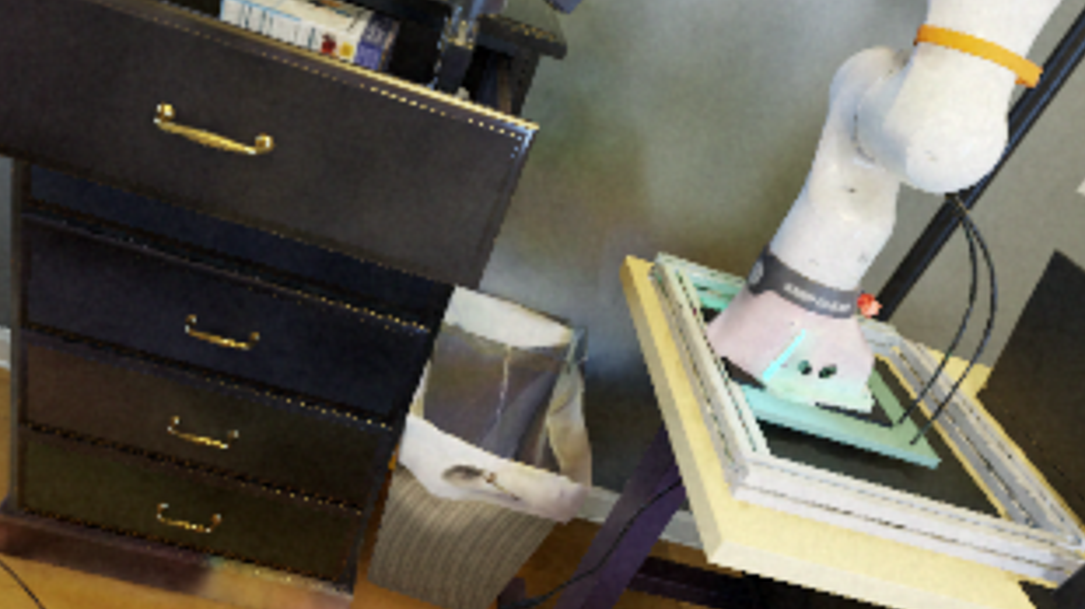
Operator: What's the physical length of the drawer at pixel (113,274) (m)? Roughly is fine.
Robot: 0.6
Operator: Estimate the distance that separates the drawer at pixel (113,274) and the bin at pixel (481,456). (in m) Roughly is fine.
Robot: 0.7
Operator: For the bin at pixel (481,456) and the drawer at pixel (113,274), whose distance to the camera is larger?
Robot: bin
